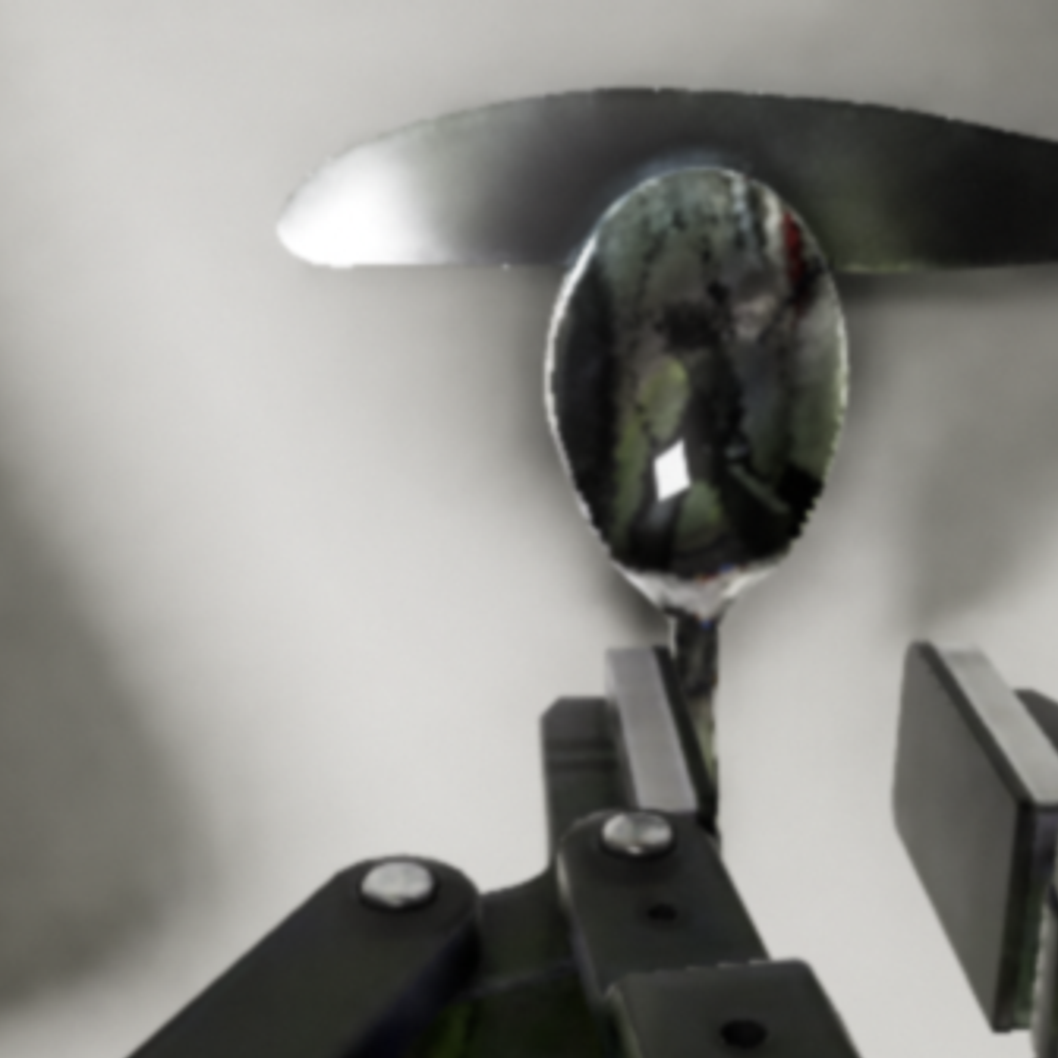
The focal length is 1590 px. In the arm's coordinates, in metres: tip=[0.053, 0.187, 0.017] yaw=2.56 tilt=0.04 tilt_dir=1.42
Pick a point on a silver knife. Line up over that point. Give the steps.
Silver knife: at (439, 199)
Where the gripper would land: (739, 644)
Gap right in the image ≈ -0.035 m
Gap up in the image ≈ 0.053 m
Image right, in the arm's axes = (cos(yaw), sin(yaw)) = (cos(2.56), sin(2.56)) = (-0.836, 0.549)
Image up, in the arm's axes = (-sin(yaw), cos(yaw)) = (-0.549, -0.836)
Move = gap right × image right + gap up × image up = -0.035 × (-0.836, 0.549) + 0.053 × (-0.549, -0.836) = (0.000, -0.064) m
Goal = tip + move = (0.053, 0.187) + (0.000, -0.064) = (0.053, 0.123) m
Length of the move = √(0.000² + (-0.064)²) = 0.064 m
Lined up already (within 0.02 m)? 0.064 ≥ 0.02, so no
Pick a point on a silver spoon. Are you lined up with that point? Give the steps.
Silver spoon: at (691, 316)
Where the gripper would land: (739, 644)
Gap right in the image ≈ -0.009 m
Gap up in the image ≈ 0.042 m
Image right, in the arm's axes = (cos(yaw), sin(yaw)) = (cos(2.56), sin(2.56)) = (-0.836, 0.549)
Image up, in the arm's axes = (-sin(yaw), cos(yaw)) = (-0.549, -0.836)
Move = gap right × image right + gap up × image up = -0.009 × (-0.836, 0.549) + 0.042 × (-0.549, -0.836) = (-0.016, -0.040) m
Goal = tip + move = (0.053, 0.187) + (-0.016, -0.040) = (0.037, 0.147) m
Length of the move = √((-0.016)² + (-0.040)²) = 0.043 m
Lined up (within 0.02 m)? 0.043 ≥ 0.02, so no
